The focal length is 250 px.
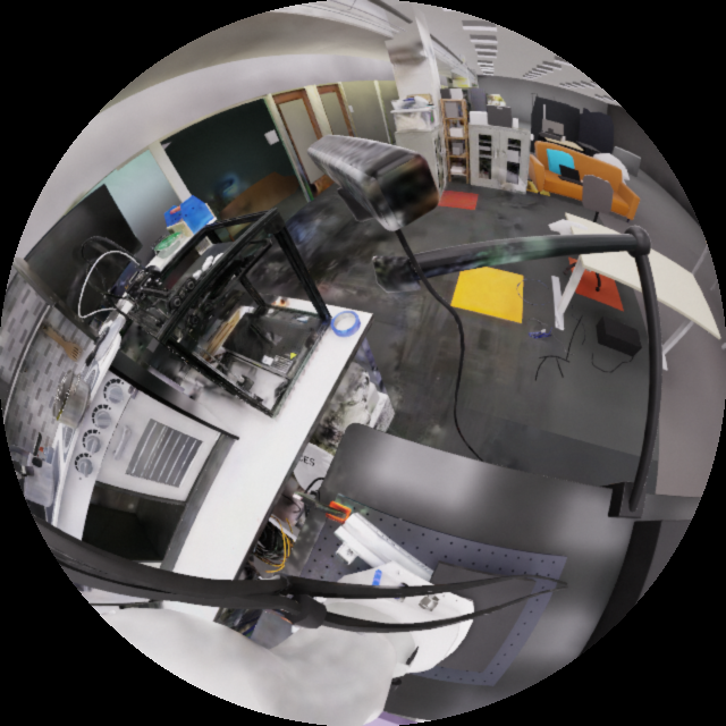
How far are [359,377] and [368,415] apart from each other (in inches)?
6.65

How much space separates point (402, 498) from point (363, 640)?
0.906 feet

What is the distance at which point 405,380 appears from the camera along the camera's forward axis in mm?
1705

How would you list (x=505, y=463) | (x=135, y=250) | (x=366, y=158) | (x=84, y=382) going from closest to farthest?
(x=366, y=158), (x=84, y=382), (x=135, y=250), (x=505, y=463)

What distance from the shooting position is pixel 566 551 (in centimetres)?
25.0

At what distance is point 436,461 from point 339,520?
198 mm

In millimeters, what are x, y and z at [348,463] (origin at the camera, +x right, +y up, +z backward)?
(-26, -187, -443)

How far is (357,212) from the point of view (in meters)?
0.16

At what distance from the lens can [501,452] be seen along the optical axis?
4.273 feet

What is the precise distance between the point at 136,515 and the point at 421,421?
163.0cm

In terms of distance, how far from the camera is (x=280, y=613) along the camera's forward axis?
280mm

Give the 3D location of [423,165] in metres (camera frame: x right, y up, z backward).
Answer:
(0.024, 0.077, -0.075)

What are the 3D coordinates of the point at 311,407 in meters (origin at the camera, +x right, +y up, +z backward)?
(-0.162, -0.141, -0.770)

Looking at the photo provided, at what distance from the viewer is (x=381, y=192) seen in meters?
0.08

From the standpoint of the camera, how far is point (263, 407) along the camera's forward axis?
0.70 m

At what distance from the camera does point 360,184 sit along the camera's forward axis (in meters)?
0.08

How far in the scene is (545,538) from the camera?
280mm

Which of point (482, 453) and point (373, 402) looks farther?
point (482, 453)

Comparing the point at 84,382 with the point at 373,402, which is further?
the point at 373,402

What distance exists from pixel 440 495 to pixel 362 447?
0.17 m

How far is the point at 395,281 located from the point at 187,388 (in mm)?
1138

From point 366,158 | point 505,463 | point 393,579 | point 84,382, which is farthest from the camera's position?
point 505,463

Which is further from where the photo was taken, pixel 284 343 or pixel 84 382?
pixel 284 343
